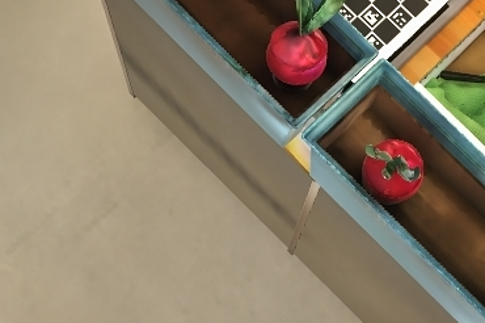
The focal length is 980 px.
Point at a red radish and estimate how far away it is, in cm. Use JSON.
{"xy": [382, 167], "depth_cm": 79.0}
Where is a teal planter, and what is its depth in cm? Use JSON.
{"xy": [465, 218], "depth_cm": 85.0}
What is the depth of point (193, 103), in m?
1.227
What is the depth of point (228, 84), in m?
0.873
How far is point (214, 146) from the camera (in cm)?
133.3
